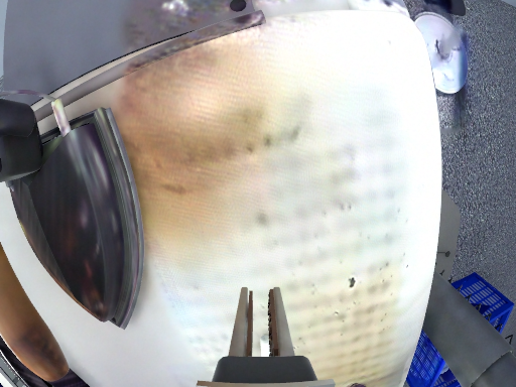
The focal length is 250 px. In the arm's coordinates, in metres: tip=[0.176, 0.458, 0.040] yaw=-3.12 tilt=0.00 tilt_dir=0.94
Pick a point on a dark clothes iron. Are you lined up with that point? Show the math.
Dark clothes iron: pixel (43, 174)
Going straight down, the gripper lands at: (259, 247)
Error right in the image ≈ -0.178 m
Error up in the image ≈ 0.078 m
Image right, in the arm's axes = (cos(yaw), sin(yaw)) = (cos(-3.12), sin(-3.12)) = (-1.000, -0.022)
Image up, in the arm's axes = (-sin(yaw), cos(yaw)) = (0.022, -1.000)
Move = error right · image right + error up · image up = -0.178 · (-1.000, -0.022) + 0.078 · (0.022, -1.000) = (0.180, -0.074) m
Goal = tip + move = (0.176, 0.458) + (0.180, -0.074) = (0.356, 0.384) m
Length of the move = √(0.180² + (-0.074)²) = 0.195 m
Lined up (within 0.02 m)? 0.195 ≥ 0.02, so no
